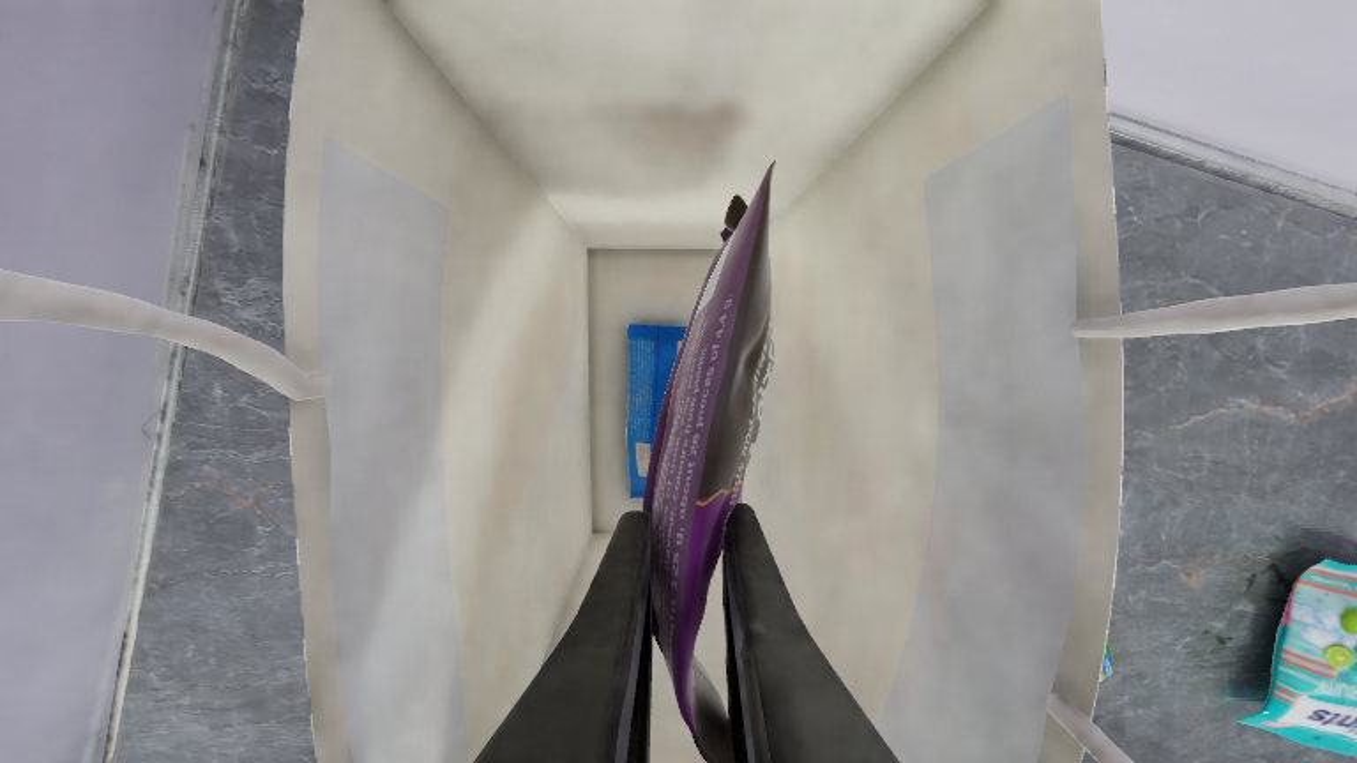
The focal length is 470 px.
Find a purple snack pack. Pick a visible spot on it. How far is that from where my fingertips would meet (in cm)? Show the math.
Where the fingertips would meet: at (685, 534), depth ≈ 10.3 cm
Purple snack pack: at (711, 483), depth ≈ 8.2 cm
Forward = object depth - fingertip depth = 8.2 - 10.3 = -2.1 cm
Right of the fingertips ≈ 0.4 cm
Down from the fingertips ≈ -1.6 cm
Straight-line distance = √(forward² + right² + down²) = √((-2.1)² + 0.4² + (-1.6)²) = 2.7 cm
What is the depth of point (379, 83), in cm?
8.4
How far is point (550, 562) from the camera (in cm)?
25.5
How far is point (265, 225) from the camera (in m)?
0.32
